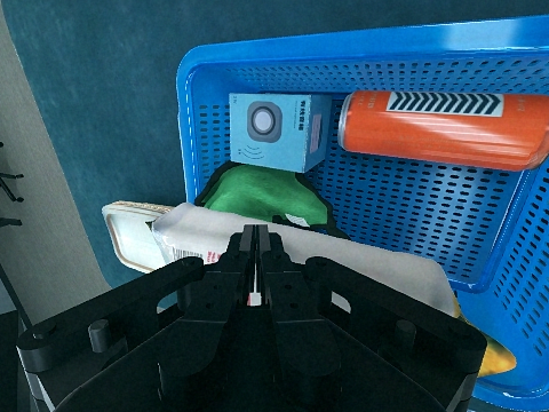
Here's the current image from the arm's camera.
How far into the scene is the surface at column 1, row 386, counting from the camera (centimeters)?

9.0 centimeters.

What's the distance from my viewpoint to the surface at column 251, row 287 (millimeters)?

125 millimeters.

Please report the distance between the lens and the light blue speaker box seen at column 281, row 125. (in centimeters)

25.3 centimeters.

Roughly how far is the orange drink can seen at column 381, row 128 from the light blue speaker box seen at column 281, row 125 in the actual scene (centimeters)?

8.7 centimeters.

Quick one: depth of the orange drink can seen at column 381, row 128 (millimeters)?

232 millimeters.

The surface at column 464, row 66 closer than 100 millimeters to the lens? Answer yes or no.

No.

